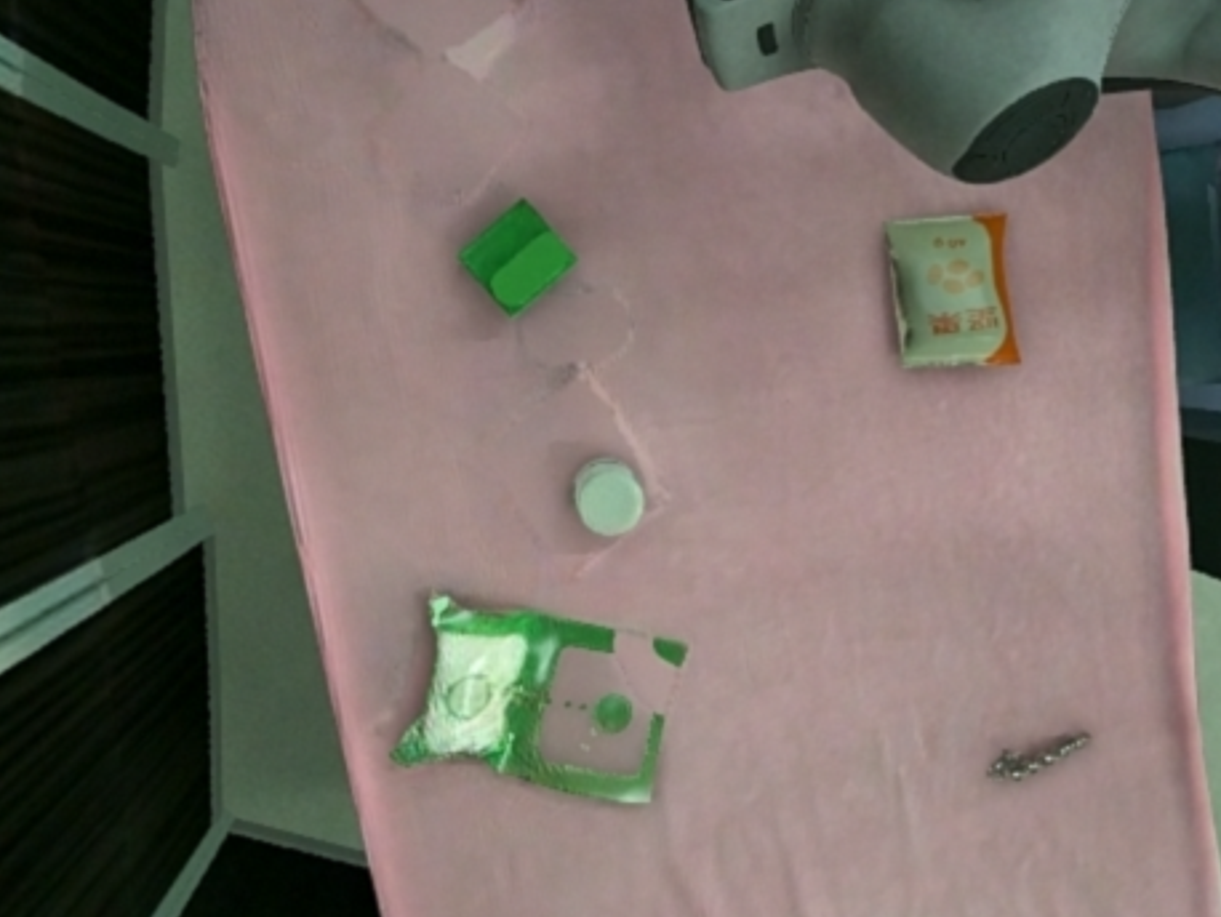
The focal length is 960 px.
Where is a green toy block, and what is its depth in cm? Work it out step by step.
Position in the image: (510, 251)
Opposite edges: (483, 287), (551, 228)
Size in the image = √((551 - 483)² + (287 - 228)²) = 90 px
True size ≈ 6.7 cm
Distance from the camera = focal length × true size / size in the image = 960 × 6.7 / 90 = 71.5 cm
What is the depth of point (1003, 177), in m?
0.477
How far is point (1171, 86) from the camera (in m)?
0.521
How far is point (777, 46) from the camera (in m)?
0.534
